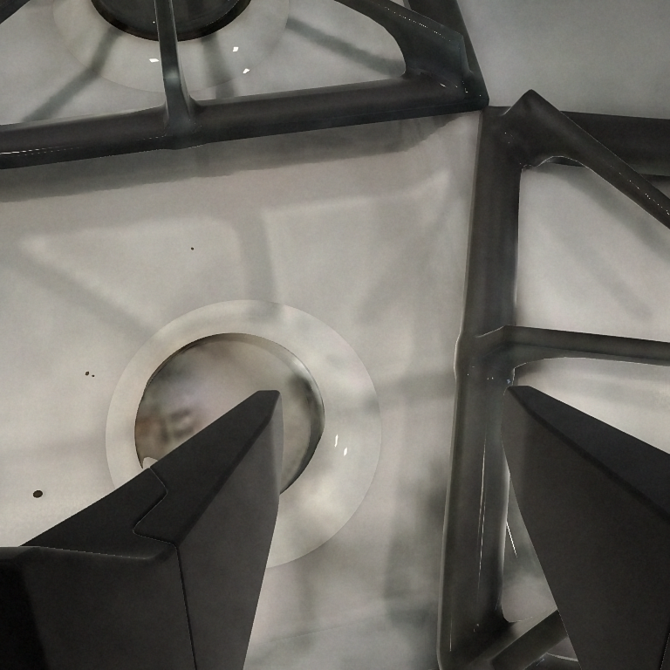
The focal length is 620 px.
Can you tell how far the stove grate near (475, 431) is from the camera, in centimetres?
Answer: 21.7
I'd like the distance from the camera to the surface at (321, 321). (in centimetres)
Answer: 26.3
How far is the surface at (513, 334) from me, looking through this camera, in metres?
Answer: 0.206
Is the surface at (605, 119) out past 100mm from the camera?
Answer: yes
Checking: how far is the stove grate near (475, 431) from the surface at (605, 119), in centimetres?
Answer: 14.5
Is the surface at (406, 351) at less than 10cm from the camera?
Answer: no
